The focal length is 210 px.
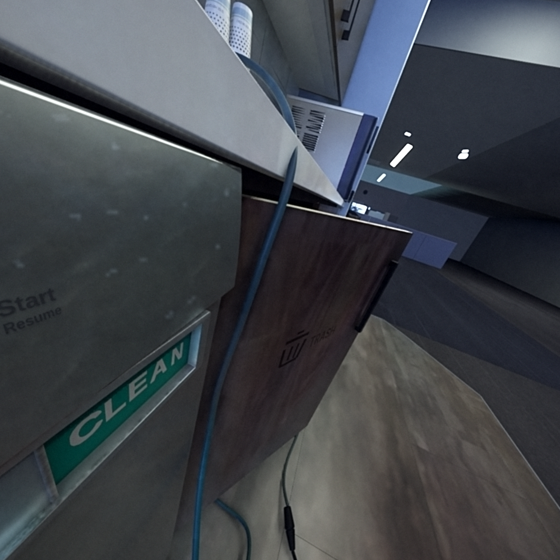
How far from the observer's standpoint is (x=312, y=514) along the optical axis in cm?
59.9

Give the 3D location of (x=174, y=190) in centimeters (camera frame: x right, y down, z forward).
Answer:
(-4.4, -3.8, 9.1)

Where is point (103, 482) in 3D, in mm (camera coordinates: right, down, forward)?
(-105, 122, 125)

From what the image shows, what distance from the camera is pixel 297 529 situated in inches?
22.17

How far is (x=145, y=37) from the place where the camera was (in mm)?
64

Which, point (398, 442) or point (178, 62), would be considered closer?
point (178, 62)

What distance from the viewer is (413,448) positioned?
2.844 feet

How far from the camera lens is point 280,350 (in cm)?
35.4

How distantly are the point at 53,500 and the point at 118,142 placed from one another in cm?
13.2

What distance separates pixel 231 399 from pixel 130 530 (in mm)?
160

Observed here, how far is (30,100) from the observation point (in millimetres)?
48

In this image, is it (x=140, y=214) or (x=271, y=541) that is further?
(x=271, y=541)

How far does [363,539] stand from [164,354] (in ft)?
2.919

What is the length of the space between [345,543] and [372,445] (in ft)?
1.105

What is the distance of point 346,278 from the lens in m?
0.377

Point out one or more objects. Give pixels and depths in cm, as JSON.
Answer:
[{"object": "blue cable", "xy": [201, 473], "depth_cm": 29.1}]

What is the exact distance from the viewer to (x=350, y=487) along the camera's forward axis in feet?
2.241

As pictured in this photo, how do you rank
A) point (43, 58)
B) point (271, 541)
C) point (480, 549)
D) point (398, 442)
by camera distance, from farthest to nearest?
point (398, 442) → point (480, 549) → point (271, 541) → point (43, 58)
